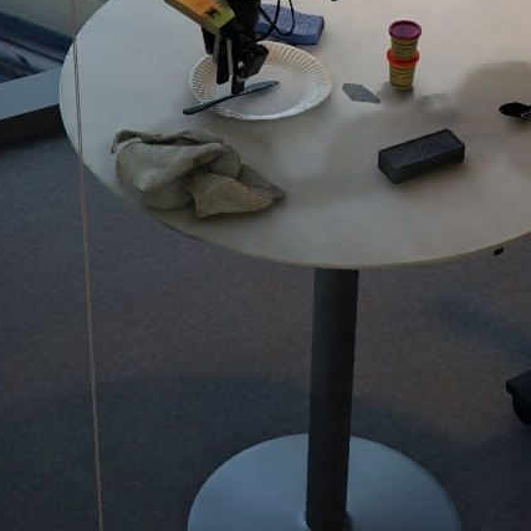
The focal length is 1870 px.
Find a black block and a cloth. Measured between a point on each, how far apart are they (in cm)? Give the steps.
Black block: pixel (439, 146), depth ≈ 279.9 cm
Cloth: pixel (221, 188), depth ≈ 271.1 cm
Gap across the image ≈ 33.5 cm
Depth gap = 279.9 − 271.1 = 8.8 cm
Total distance = √(gap across the image² + depth gap²) = √(33.5² + 8.8²) = 34.6 cm
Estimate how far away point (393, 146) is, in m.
2.799
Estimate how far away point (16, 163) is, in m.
4.635
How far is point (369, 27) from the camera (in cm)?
310.7
